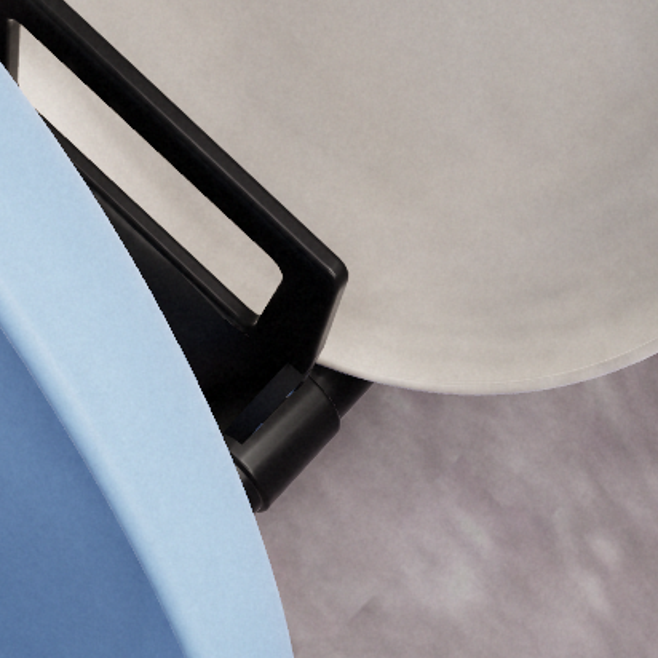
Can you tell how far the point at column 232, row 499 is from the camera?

88 millimetres.

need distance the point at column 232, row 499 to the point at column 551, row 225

160 millimetres.

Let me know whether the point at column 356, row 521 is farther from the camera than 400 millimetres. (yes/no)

No.

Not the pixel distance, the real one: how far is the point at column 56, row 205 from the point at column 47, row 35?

154 millimetres.

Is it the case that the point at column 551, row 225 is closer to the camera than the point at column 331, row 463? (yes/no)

Yes.

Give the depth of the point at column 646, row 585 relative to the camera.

300 millimetres.

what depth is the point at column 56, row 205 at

78 millimetres.

